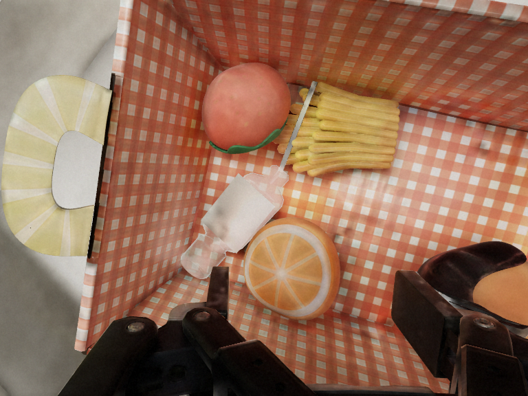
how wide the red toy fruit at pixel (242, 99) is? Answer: 1.9 inches
